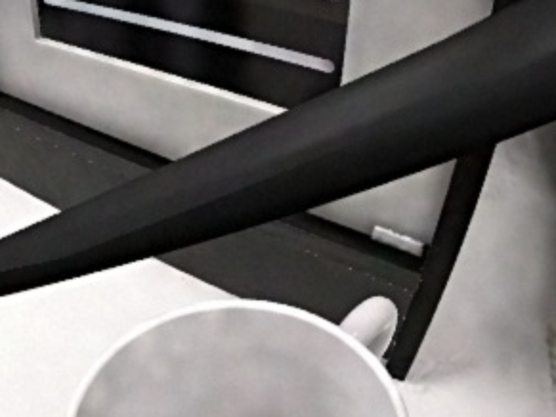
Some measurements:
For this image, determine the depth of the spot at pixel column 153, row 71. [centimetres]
25.9

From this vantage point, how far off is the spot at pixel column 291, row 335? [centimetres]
13.0

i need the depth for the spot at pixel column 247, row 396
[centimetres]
15.1

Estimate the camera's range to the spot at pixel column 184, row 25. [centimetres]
23.8

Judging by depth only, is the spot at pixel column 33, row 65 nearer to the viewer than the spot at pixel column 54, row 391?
No.

